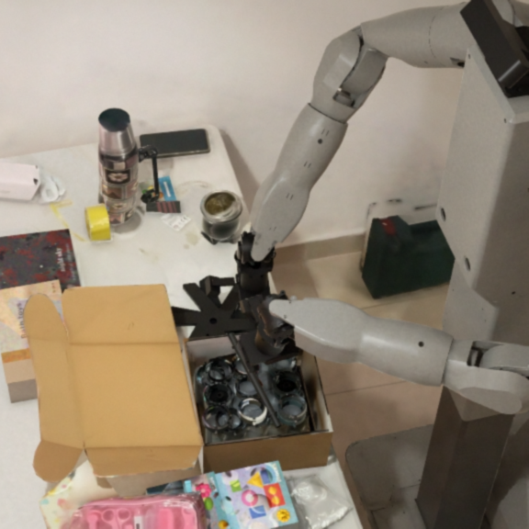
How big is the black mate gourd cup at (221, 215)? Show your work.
Real span ~ 11.4 cm
Edges: (221, 190), (221, 239)
Apparent span = 239 - 190 = 49 px
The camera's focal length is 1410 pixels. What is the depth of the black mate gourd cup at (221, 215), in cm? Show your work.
Depth = focal length * real span / apparent span = 1410 * 11.4 / 49 = 328.0 cm
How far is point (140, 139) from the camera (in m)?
3.507
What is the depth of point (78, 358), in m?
2.872
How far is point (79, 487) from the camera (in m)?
2.712
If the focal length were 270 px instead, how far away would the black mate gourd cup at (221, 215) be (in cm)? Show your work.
Depth = focal length * real span / apparent span = 270 * 11.4 / 49 = 62.8 cm
